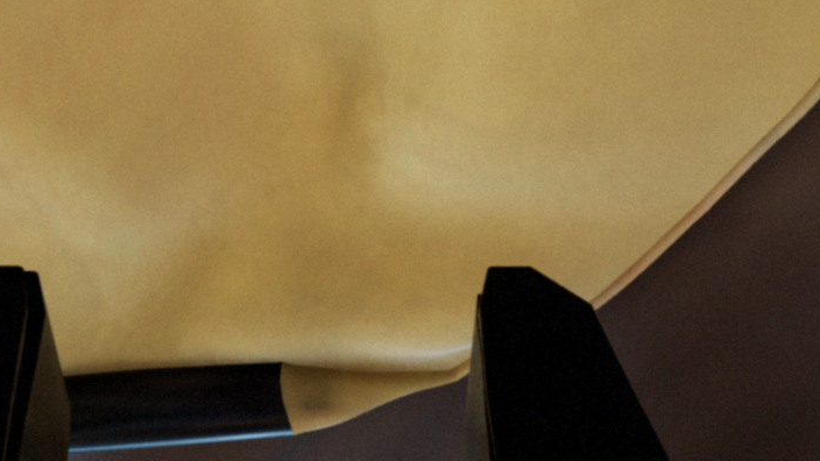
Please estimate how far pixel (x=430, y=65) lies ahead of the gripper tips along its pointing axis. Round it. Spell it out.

Five centimetres.

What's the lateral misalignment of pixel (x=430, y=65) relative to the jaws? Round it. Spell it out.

Two centimetres right.

